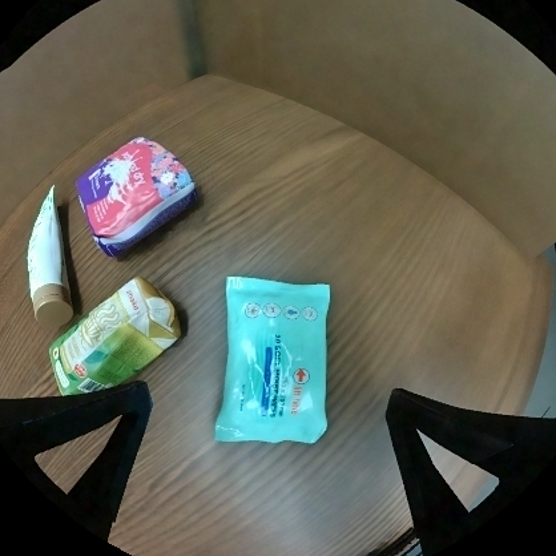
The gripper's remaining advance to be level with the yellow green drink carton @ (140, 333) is eight centimetres.
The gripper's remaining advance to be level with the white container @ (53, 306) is seven centimetres.
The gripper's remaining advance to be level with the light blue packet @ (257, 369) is seven centimetres.
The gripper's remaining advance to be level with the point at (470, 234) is sixteen centimetres.
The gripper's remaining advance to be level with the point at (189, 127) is twenty-seven centimetres.
